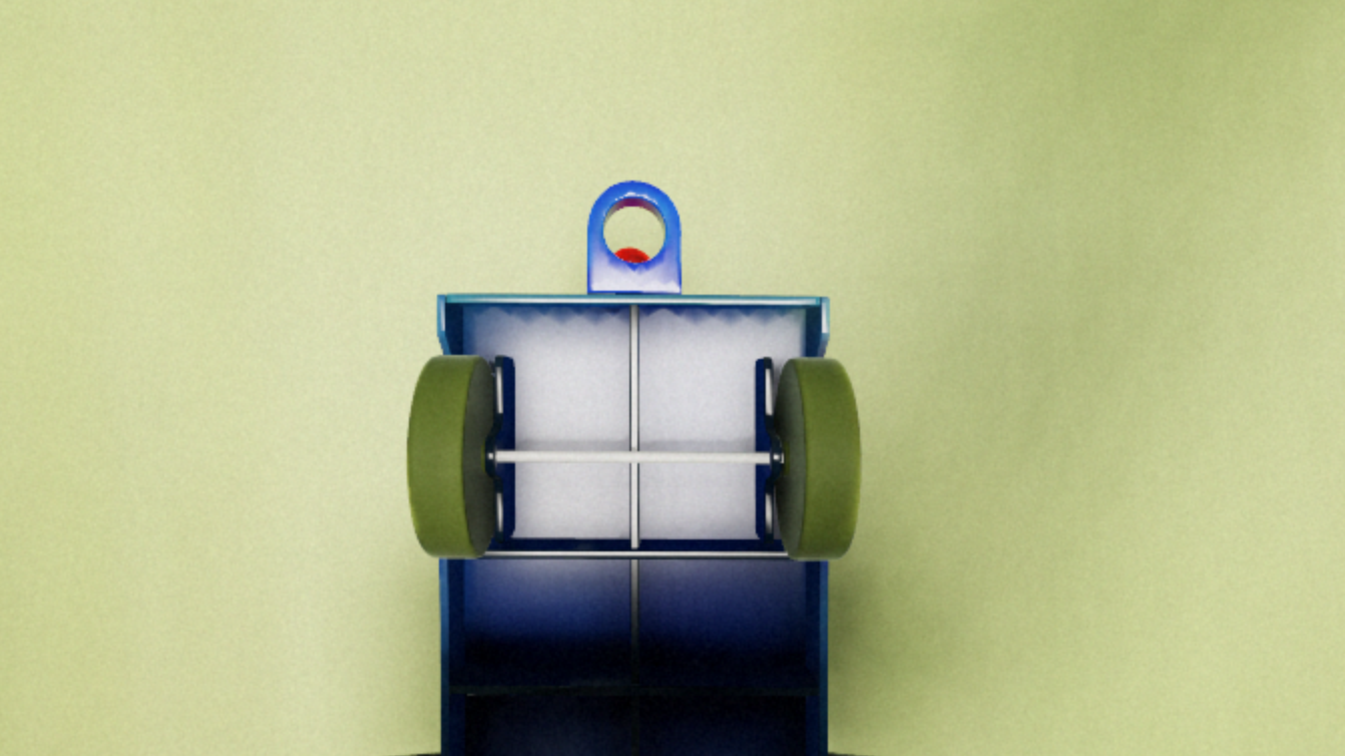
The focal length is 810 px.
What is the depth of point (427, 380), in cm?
13.4
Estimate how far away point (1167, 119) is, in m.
0.245
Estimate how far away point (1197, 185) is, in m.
0.245
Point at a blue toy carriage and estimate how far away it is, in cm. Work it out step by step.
Pixel: (584, 438)
Edges: (425, 551), (827, 567)
Size in pixels = √((827 - 425)² + (567 - 551)²) = 402 px
Actual size ≈ 7.5 cm
Depth = focal length · actual size / size in pixels = 810 · 7.5 / 402 = 15.1 cm
